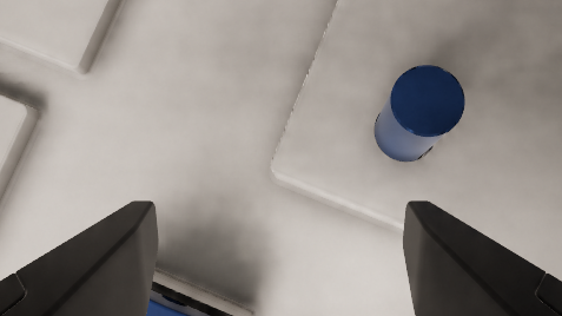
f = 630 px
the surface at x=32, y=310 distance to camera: 76 mm
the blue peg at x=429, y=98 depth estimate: 136 mm
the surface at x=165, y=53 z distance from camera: 192 mm
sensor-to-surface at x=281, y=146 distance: 172 mm
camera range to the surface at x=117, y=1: 192 mm
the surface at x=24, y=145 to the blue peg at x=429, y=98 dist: 121 mm
